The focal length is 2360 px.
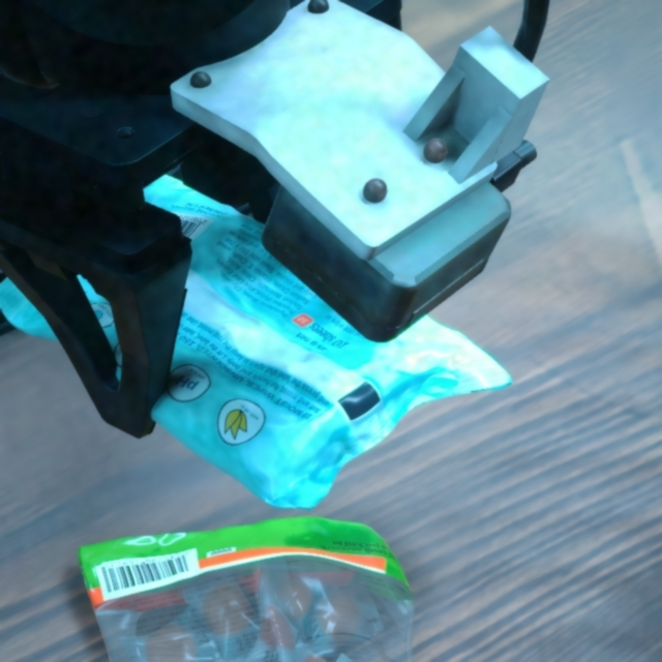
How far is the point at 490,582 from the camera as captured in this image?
91.3cm

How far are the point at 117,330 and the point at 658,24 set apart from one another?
583 millimetres

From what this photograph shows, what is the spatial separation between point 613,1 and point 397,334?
0.608 meters

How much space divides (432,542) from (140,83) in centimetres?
40.0

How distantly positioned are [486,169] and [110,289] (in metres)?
0.095

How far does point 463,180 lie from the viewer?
21.13 inches

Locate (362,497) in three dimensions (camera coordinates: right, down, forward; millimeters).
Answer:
(13, 66, 935)

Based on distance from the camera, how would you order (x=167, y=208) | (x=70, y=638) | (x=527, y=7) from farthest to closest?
(x=70, y=638) → (x=167, y=208) → (x=527, y=7)

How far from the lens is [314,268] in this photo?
53.9 centimetres

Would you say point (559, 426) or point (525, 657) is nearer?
point (525, 657)

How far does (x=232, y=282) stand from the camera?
25.29 inches

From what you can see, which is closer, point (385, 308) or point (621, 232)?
point (385, 308)

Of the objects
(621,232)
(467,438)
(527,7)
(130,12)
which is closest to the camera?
(130,12)

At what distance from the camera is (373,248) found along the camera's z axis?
52.1 centimetres

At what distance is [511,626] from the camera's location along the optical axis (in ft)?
2.958

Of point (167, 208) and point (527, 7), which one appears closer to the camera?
point (527, 7)

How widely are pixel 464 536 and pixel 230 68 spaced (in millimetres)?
405

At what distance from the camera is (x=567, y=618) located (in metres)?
0.905

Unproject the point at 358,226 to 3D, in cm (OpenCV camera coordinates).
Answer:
(0.6, -2.3, 52.2)

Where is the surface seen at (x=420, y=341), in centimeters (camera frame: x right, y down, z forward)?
(2.4, 0.3, 62.3)

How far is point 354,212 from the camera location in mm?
524

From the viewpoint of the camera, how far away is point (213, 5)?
18.39 inches

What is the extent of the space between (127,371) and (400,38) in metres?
0.112
